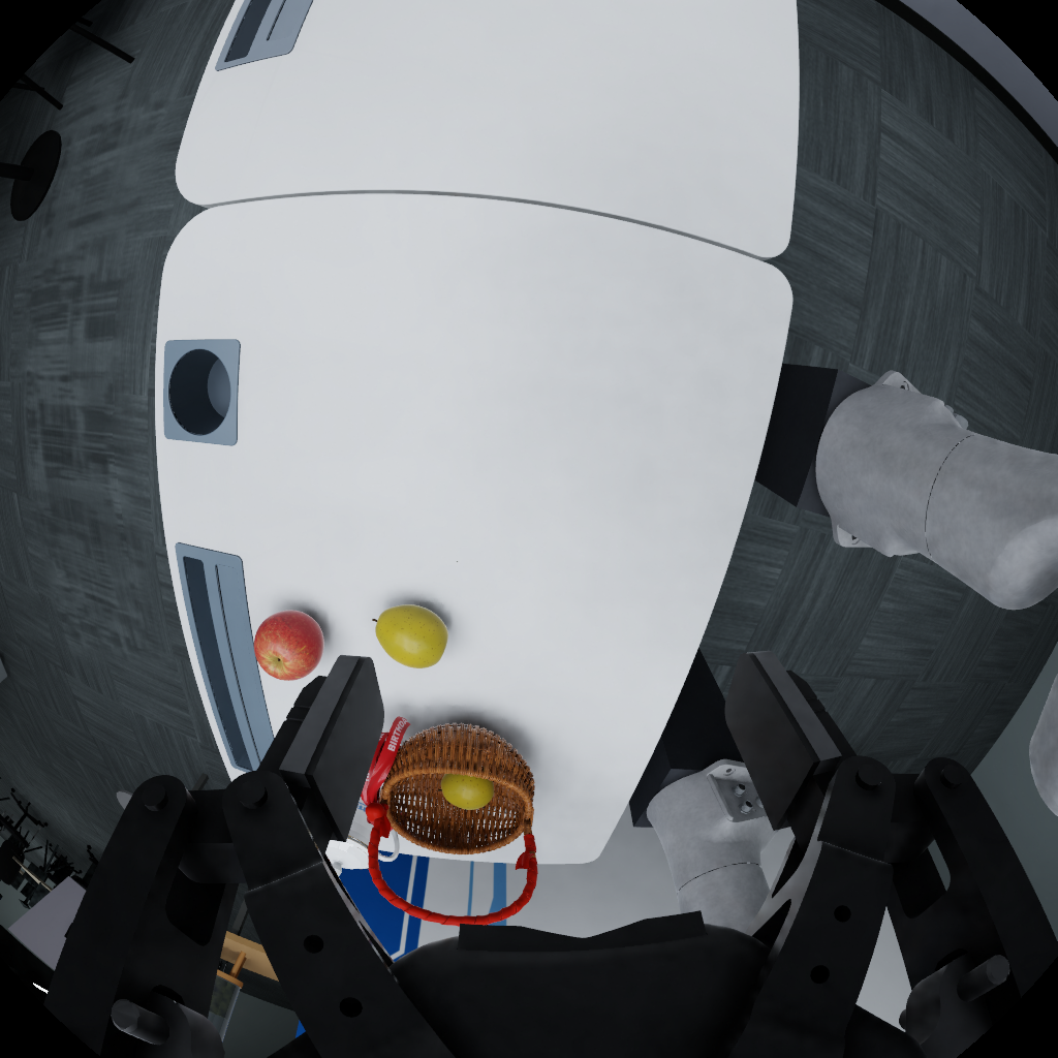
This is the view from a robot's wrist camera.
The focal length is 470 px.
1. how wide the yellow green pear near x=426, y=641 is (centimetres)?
5.8 cm
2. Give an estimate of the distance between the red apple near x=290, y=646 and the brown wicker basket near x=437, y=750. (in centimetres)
17.1 cm
